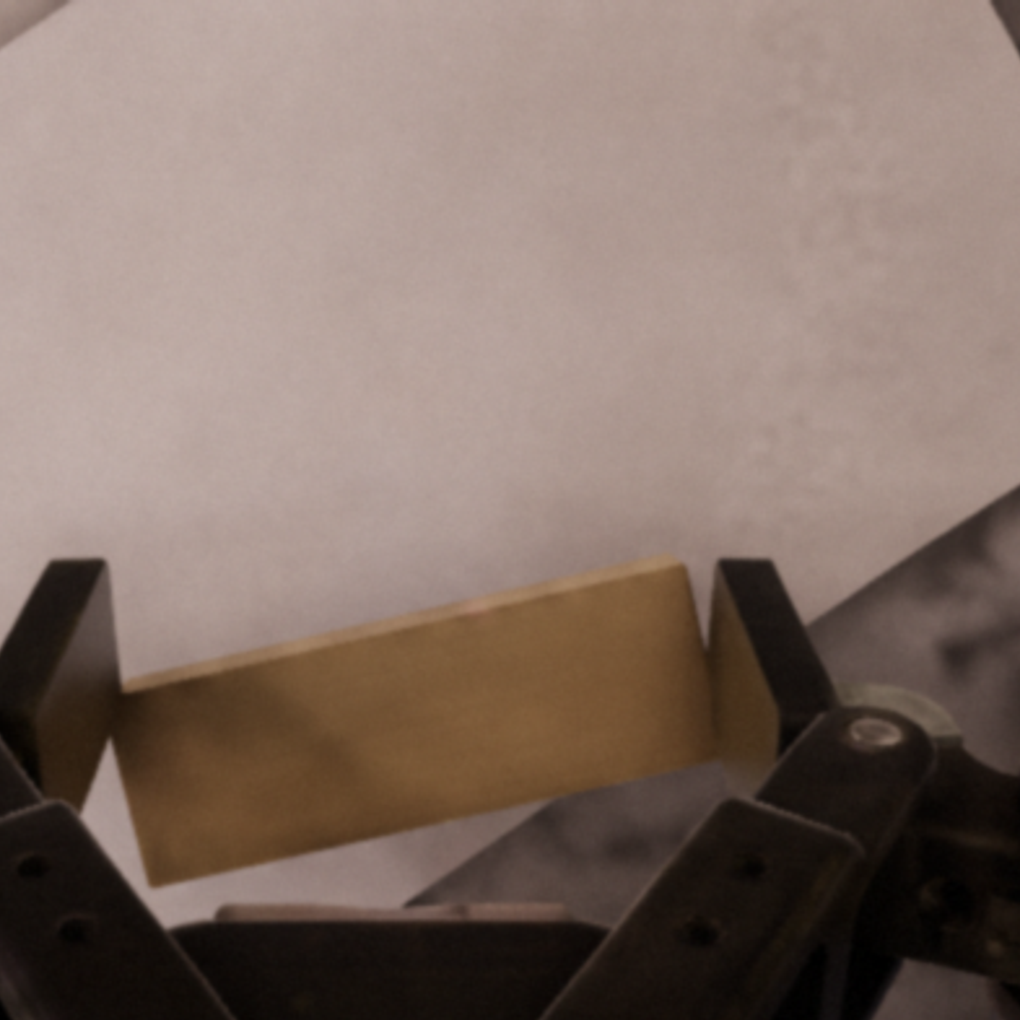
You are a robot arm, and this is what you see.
Q1. What's the z-distance of the wooden block from the camera? Use a full sentence.
A1. Seen from the camera, the wooden block lies at a depth of 18.3 centimetres.

Q2. Could you tell me how long the wooden block is in the real world? Use a full sentence.
A2. The longest measurement of the wooden block is around 7.5 centimetres.

Q3. To pick up the wooden block, how wide is it across? Use a full sentence.
A3. The real-world width of the wooden block is close to 2.7 centimetres.

